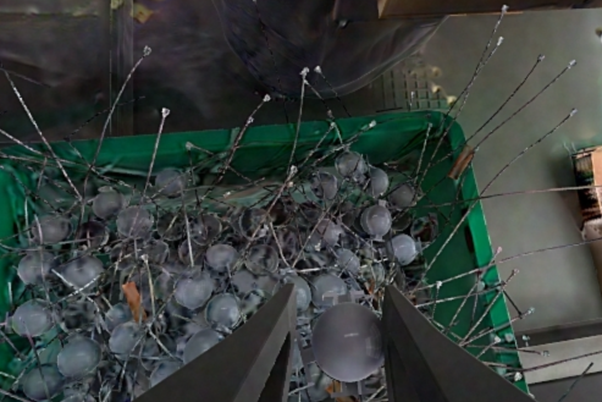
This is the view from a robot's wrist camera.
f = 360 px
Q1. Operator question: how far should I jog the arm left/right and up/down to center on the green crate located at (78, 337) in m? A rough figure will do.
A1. 0.17 to the left / 0.11 down

